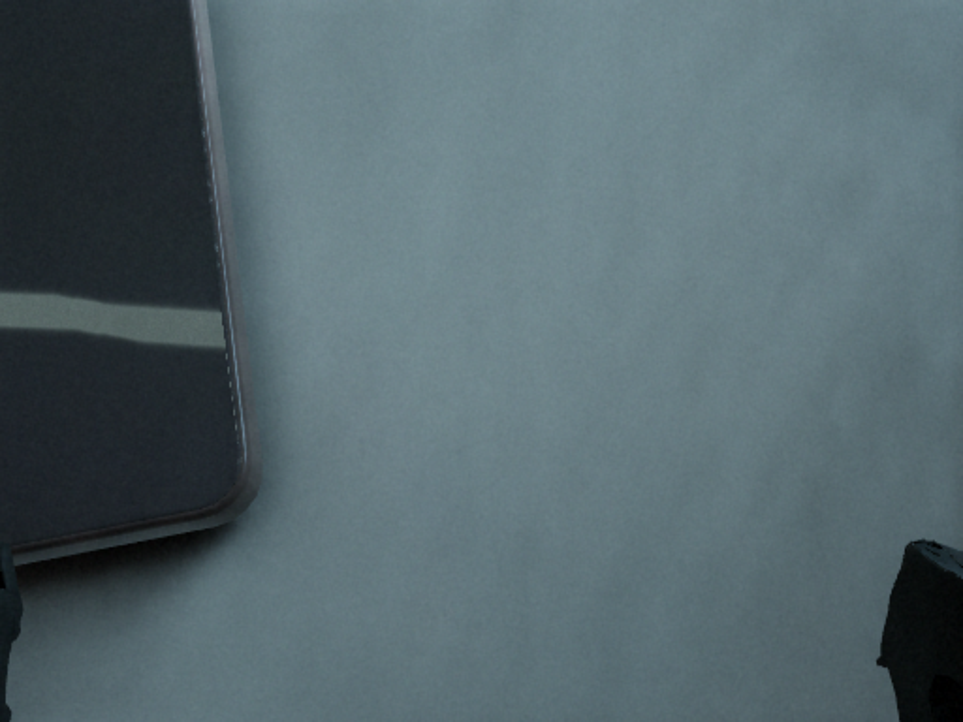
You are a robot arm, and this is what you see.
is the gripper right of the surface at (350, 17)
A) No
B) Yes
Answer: B
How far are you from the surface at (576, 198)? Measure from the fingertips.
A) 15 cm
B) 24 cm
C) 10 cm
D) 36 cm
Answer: C
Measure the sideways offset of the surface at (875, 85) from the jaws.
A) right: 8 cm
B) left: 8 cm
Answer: A
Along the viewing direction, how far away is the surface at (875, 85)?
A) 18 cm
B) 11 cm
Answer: A
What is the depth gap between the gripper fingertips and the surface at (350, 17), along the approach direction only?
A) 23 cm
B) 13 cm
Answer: B
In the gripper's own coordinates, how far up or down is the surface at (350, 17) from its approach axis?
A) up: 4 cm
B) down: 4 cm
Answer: A
